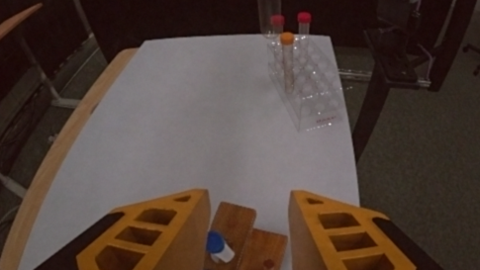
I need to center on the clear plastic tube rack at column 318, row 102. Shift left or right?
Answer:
right
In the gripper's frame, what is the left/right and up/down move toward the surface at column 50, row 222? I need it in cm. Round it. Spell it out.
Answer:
thirty-three centimetres to the left, then twenty-one centimetres down
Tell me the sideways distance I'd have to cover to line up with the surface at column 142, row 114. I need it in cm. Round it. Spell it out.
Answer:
twenty-one centimetres to the left
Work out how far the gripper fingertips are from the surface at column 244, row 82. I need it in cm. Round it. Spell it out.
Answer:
thirty-seven centimetres
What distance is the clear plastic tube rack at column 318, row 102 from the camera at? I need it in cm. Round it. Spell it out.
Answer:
thirty-two centimetres
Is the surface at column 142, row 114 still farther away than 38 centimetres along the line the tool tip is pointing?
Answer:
no
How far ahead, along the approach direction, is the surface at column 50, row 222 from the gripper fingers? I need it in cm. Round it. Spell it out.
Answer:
nine centimetres
